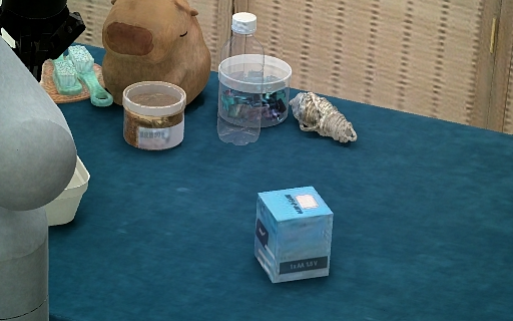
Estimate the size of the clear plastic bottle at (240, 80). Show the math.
True size ~ 15.4 cm
Edge pixels: (237, 145), (243, 34)
Apparent size = sqrt((243 - 237)**2 + (145 - 34)**2) = 111 px
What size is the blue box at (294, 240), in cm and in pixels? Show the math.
True size ~ 11.0 cm
Edge pixels: (294, 188), (294, 279)
Apparent size = 279 - 188 = 91 px
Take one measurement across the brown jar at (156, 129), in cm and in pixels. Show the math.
True size ~ 8.0 cm
Edge pixels: (123, 129), (183, 130)
Apparent size = sqrt((183 - 123)**2 + (130 - 129)**2) = 60 px
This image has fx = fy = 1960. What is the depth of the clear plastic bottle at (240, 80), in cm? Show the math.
Distance = focal length * true size / apparent size = 1960 * 15.4 / 111 = 271.9 cm
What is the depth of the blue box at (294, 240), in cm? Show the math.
Distance = focal length * true size / apparent size = 1960 * 11.0 / 91 = 236.9 cm
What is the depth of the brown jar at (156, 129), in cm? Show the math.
Distance = focal length * true size / apparent size = 1960 * 8.0 / 60 = 261.3 cm
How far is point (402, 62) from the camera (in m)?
3.216
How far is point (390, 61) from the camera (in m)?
3.227
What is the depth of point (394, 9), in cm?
318.5
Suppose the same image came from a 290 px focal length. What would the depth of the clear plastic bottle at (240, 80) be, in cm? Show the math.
Distance = focal length * true size / apparent size = 290 * 15.4 / 111 = 40.2 cm
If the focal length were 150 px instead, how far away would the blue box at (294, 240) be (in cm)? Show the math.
Distance = focal length * true size / apparent size = 150 * 11.0 / 91 = 18.1 cm
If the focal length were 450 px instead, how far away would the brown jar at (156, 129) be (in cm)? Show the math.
Distance = focal length * true size / apparent size = 450 * 8.0 / 60 = 60.0 cm
